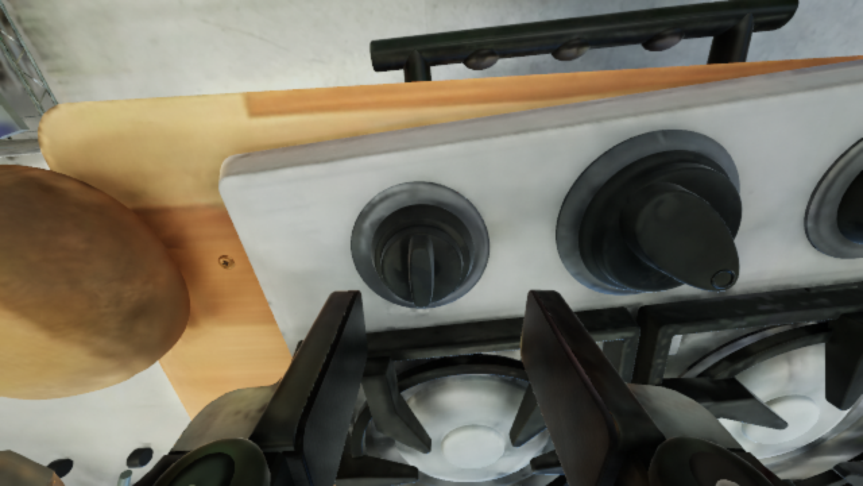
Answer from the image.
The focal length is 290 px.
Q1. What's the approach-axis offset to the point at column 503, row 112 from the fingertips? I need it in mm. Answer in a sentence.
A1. Measured along the approach axis, the fingertips are short of the point at column 503, row 112 by 49 mm.

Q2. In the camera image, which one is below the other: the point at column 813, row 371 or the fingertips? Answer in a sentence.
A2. The point at column 813, row 371 appears below the fingertips in the camera image.

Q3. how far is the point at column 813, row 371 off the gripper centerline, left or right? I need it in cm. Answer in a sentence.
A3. The lateral offset of the point at column 813, row 371 from the gripper fingertips is 15.7 cm to the right.

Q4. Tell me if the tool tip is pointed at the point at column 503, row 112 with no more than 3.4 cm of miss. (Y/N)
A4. N

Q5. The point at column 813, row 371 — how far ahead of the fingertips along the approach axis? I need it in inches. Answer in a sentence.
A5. The forward distance from the fingertips along the gripper's pointing direction to the point at column 813, row 371 is 1.1 in.

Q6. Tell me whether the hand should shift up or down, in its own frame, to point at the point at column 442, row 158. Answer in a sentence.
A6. In the gripper frame, the vertical direction toward the point at column 442, row 158 is up.

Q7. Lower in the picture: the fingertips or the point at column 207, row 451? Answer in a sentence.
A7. In the picture, the point at column 207, row 451 appears lower than the fingertips.

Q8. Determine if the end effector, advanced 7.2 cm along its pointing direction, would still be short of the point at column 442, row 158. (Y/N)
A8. N

